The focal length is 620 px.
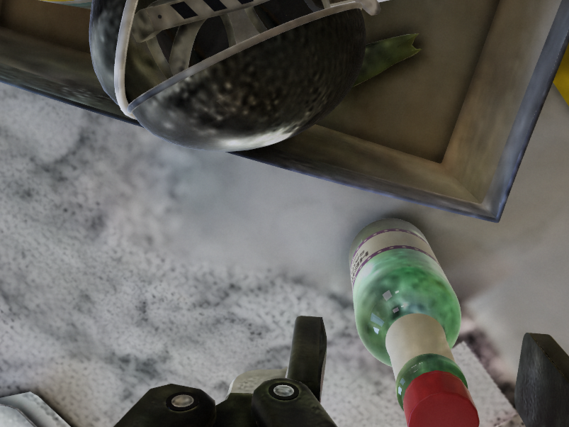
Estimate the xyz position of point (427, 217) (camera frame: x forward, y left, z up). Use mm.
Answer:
(365, -85, -2)

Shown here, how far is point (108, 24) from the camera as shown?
18.6cm

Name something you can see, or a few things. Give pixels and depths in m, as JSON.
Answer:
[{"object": "green bottle", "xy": [387, 308], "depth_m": 0.266}, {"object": "green wrapper", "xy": [385, 54], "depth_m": 0.333}]

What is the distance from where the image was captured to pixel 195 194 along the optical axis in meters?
0.37

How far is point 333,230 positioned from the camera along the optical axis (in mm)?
371

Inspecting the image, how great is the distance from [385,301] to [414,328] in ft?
0.08

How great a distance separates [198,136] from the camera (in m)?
0.20

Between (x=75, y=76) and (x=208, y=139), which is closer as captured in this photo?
(x=208, y=139)

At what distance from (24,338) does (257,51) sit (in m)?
0.30

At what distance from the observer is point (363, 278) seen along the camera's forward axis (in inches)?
11.65

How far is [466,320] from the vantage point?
379 mm

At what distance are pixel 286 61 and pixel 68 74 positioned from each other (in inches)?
5.36

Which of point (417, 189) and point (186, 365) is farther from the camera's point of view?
point (186, 365)

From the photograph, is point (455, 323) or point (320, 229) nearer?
point (455, 323)

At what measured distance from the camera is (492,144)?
0.27m

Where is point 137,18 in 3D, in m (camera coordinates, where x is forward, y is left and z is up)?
(0.232, 0.054, 0.072)

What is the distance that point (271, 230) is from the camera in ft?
1.23

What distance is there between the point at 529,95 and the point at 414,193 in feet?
0.20
